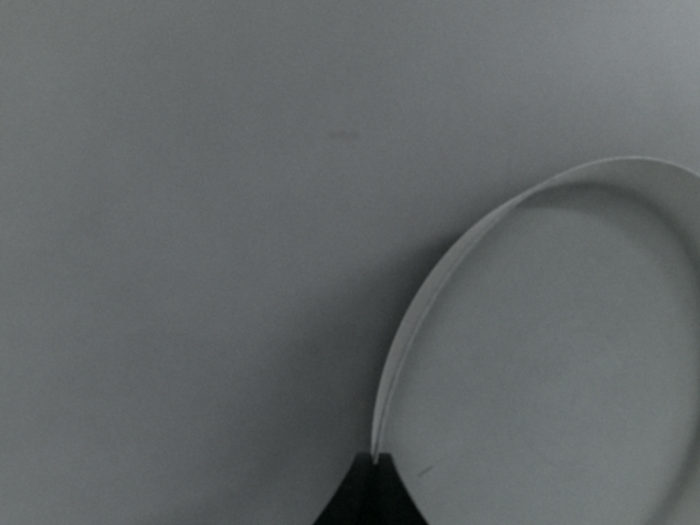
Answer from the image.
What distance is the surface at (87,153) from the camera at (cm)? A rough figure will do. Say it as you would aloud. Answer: Ten centimetres
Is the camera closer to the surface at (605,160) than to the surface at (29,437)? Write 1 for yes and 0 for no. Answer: 1
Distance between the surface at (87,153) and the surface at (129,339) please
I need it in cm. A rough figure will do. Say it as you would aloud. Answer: Six centimetres
